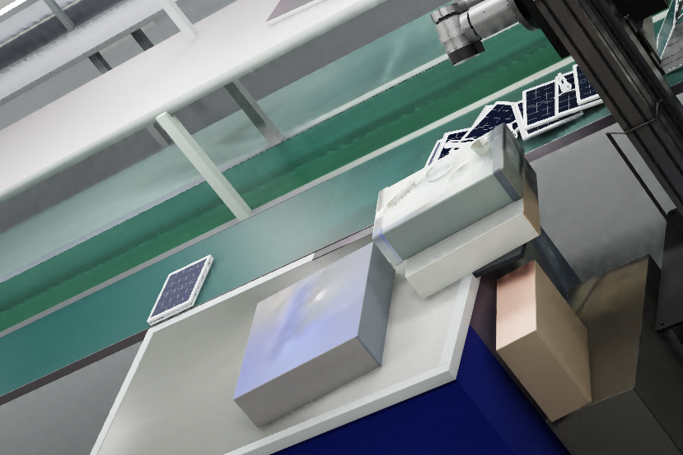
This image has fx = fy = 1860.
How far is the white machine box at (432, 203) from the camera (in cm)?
450.0
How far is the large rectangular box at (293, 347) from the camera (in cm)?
447.9
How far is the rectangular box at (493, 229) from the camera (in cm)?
450.7
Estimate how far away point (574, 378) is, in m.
4.247
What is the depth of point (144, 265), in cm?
566.4
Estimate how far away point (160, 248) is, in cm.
570.4
